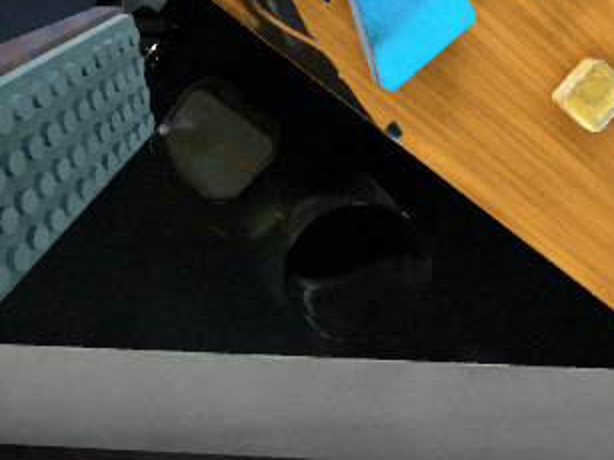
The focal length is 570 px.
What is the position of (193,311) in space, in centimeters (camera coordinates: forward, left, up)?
(125.2, 23.7, -16.7)

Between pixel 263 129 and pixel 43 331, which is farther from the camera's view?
pixel 43 331

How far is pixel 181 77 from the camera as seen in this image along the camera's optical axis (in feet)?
3.55

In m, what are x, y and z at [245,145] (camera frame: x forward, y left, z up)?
(0.945, 0.100, 0.143)

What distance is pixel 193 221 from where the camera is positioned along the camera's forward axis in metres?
1.18

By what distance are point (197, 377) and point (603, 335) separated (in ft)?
4.87

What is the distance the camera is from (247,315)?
126.0cm

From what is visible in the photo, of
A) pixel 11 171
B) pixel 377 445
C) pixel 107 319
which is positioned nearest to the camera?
pixel 377 445

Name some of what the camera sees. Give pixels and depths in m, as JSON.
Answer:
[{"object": "yellow flux box", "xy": [589, 97], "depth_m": 0.516}]

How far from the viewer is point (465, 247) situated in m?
1.22

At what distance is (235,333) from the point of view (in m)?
1.27

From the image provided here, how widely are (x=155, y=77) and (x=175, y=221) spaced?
28.8cm

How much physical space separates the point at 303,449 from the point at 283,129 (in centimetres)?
111.8

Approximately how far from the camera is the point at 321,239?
1.19 metres

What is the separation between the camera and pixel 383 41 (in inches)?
17.62

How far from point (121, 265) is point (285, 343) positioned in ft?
1.26

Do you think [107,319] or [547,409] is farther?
[107,319]

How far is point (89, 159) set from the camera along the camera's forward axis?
0.282ft
